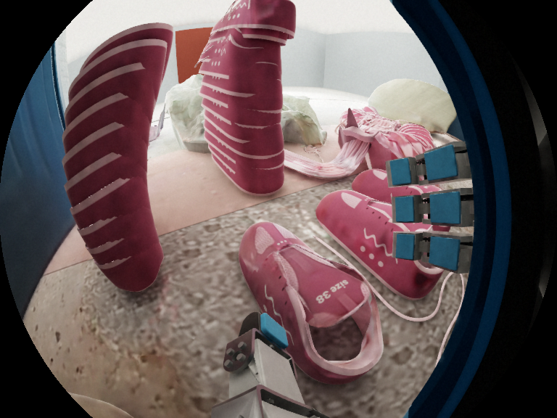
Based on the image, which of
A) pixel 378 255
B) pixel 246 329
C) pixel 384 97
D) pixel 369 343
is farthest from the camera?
pixel 384 97

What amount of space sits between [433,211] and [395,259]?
0.153 meters

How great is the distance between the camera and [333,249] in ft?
1.069

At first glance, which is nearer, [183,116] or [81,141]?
[81,141]

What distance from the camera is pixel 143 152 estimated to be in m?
0.160

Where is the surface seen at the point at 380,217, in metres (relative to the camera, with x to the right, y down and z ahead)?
(0.156, 0.013, 0.268)

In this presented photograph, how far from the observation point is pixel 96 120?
100 mm

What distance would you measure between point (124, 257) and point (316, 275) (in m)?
0.217

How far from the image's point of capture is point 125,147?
5.15 inches

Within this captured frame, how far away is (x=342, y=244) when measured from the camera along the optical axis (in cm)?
32.9

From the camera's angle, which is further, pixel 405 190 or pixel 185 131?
pixel 185 131

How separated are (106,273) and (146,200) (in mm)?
125

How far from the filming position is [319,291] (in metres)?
0.161

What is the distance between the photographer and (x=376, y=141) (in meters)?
0.450

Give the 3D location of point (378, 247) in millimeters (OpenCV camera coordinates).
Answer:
(154, 60, 266)

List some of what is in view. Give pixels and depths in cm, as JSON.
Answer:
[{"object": "pale pink shoelace", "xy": [421, 318], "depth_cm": 20.7}, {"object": "pink striped band", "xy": [352, 150], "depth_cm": 51.5}]

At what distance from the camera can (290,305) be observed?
0.521 feet

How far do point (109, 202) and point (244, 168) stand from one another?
297mm
